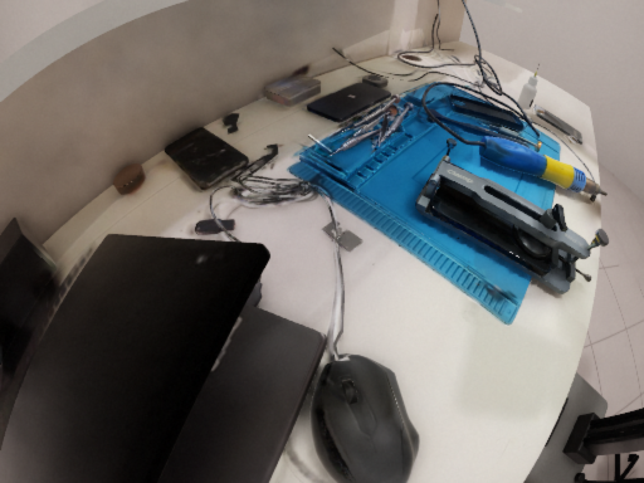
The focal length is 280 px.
Prompt: Who is nearer to the camera, the grey clamp holder at (x=536, y=229) or the white needle bottle at (x=526, y=99)?
Response: grey clamp holder

Prompt: Distance of the black computer mouse at (x=374, y=430) relative to the grey clamp holder at (x=536, y=229) in centimetres?
Response: 22.9

Prompt: How far back from pixel (x=333, y=443) is the black phone at (x=216, y=164) along the optical axis in centimetres?
Response: 19.1

Prompt: Is it the case that the black computer mouse at (x=374, y=430) is closer to the camera than pixel (x=117, y=350)?
Response: Nope.

Prompt: How far is the black phone at (x=216, y=164) away from the white needle bottle at (x=526, y=99) in centimetres?
Response: 65.5

Prompt: Tell me: pixel (x=199, y=257) or pixel (x=232, y=220), which is nearer the camera?
Response: pixel (x=199, y=257)

Prompt: Figure out whether pixel (x=131, y=320) or pixel (x=453, y=244) is nearer the camera.
Response: pixel (x=131, y=320)

